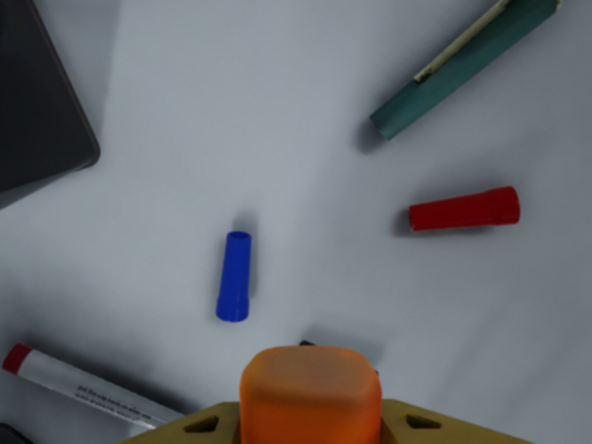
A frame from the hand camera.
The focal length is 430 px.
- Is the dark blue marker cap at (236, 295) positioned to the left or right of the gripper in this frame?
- left
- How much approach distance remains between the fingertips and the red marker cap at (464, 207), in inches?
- 3.0 inches
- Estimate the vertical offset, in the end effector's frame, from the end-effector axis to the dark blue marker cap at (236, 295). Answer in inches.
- 0.7 inches down
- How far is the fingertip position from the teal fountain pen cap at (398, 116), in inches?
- 3.8 inches
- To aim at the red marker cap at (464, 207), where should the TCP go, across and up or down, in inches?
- 2.3 inches right, 0.9 inches up
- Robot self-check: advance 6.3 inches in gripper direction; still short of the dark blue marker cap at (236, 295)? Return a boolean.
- false
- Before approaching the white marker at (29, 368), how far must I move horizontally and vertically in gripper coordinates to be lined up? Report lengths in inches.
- 4.6 inches left, 2.4 inches down
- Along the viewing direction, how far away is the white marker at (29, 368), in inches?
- 7.6 inches
